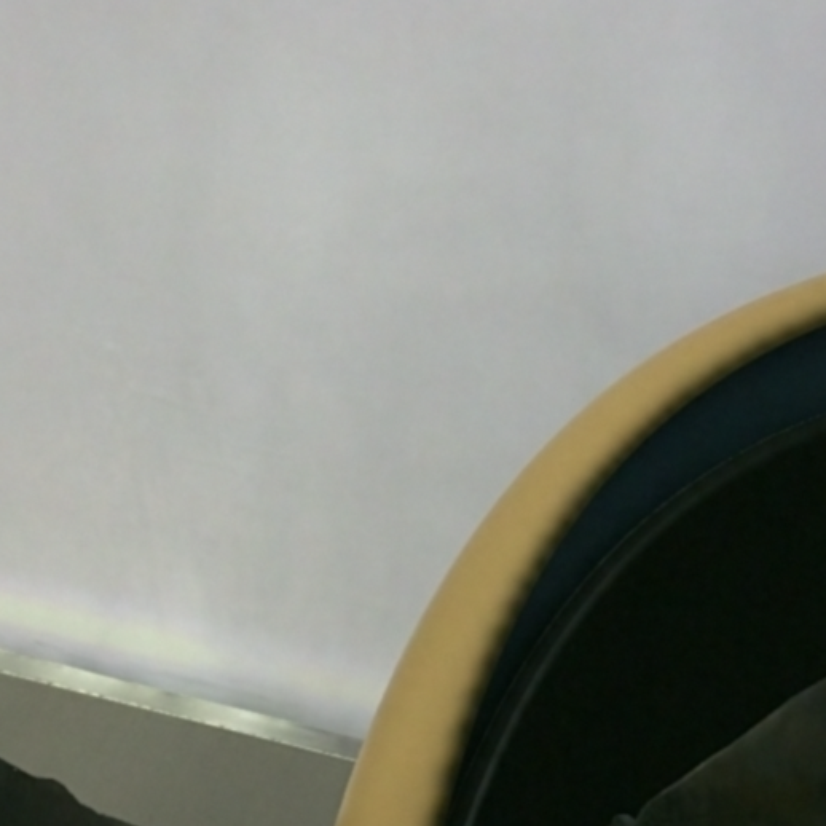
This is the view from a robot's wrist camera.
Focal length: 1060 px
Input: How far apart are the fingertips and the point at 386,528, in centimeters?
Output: About 29.0 centimetres from the point at 386,528.
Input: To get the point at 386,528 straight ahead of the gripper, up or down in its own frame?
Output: For pointing at the point at 386,528, the required vertical shift in the tool frame is down.
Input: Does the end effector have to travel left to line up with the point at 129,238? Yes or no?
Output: yes
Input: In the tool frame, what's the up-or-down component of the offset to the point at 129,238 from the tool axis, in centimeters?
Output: Target offset 2.4 centimetres up.
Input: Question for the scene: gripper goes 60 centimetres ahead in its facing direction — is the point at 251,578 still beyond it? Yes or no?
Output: no
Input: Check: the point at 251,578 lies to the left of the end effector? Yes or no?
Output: yes
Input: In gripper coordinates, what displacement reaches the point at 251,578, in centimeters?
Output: Move the gripper 6.2 centimetres left, 10.9 centimetres down and 30.6 centimetres forward.
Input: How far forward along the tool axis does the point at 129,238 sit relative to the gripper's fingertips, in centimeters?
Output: Roughly 26.3 centimetres.
